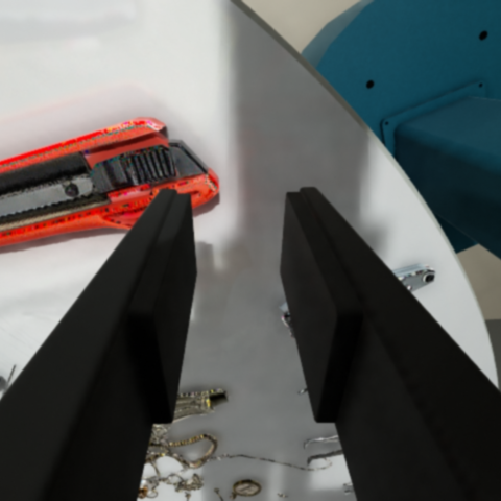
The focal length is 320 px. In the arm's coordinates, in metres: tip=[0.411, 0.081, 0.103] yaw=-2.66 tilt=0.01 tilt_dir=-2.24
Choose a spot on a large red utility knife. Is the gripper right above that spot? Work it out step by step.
Large red utility knife: at (61, 188)
Where the gripper would land: (234, 164)
Error right in the image ≈ -0.069 m
Error up in the image ≈ -0.005 m
Image right, in the arm's axes = (cos(yaw), sin(yaw)) = (cos(-2.66), sin(-2.66)) = (-0.886, -0.463)
Image up, in the arm's axes = (-sin(yaw), cos(yaw)) = (0.463, -0.886)
Move = error right · image right + error up · image up = -0.069 · (-0.886, -0.463) + (-0.005) · (0.463, -0.886) = (0.059, 0.036) m
Goal = tip + move = (0.411, 0.081) + (0.059, 0.036) = (0.470, 0.117) m
Distance to move = √(0.059² + 0.036²) = 0.069 m
Lined up (within 0.02 m)? 0.069 ≥ 0.02, so no
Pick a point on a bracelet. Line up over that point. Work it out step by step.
Bracelet: at (181, 444)
Where the gripper would land: (234, 164)
Error right in the image ≈ -0.041 m
Error up in the image ≈ -0.204 m
Image right, in the arm's axes = (cos(yaw), sin(yaw)) = (cos(-2.66), sin(-2.66)) = (-0.886, -0.463)
Image up, in the arm's axes = (-sin(yaw), cos(yaw)) = (0.463, -0.886)
Move = error right · image right + error up · image up = -0.041 · (-0.886, -0.463) + (-0.204) · (0.463, -0.886) = (-0.058, 0.200) m
Goal = tip + move = (0.411, 0.081) + (-0.058, 0.200) = (0.353, 0.281) m
Distance to move = √((-0.058)² + 0.200²) = 0.208 m
Lined up before moving (within 0.02 m)? 0.208 ≥ 0.02, so no
